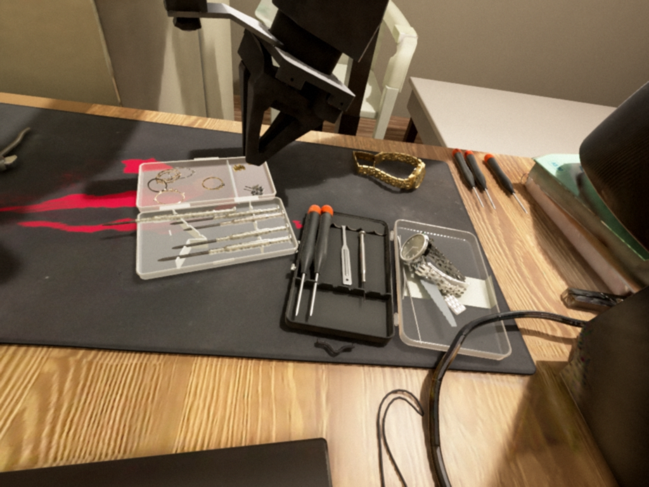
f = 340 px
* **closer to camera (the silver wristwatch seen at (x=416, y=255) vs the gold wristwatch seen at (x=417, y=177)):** the silver wristwatch
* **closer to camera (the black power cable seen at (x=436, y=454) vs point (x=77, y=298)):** the black power cable seen at (x=436, y=454)
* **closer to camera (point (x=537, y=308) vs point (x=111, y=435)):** point (x=111, y=435)
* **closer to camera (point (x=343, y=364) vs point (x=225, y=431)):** point (x=225, y=431)
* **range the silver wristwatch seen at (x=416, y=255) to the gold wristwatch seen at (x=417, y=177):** 4.7 inches
